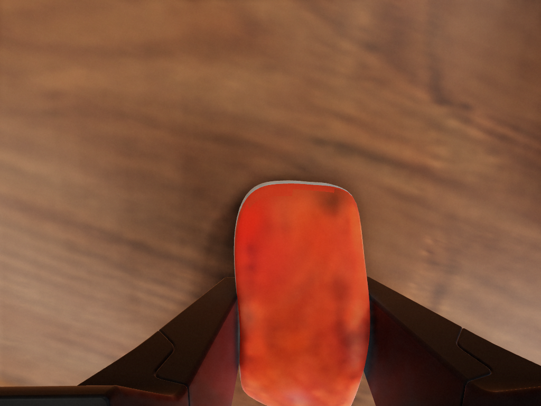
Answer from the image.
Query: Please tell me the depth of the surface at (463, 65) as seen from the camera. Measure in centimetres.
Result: It's roughly 10.8 centimetres from the lens.
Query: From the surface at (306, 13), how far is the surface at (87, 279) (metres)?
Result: Approximately 0.091 metres.
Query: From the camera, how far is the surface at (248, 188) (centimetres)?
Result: It's roughly 11.3 centimetres from the lens.
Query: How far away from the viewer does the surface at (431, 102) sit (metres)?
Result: I'd say 0.109 metres.
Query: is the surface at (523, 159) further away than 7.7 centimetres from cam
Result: yes
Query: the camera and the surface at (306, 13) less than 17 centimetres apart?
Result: yes
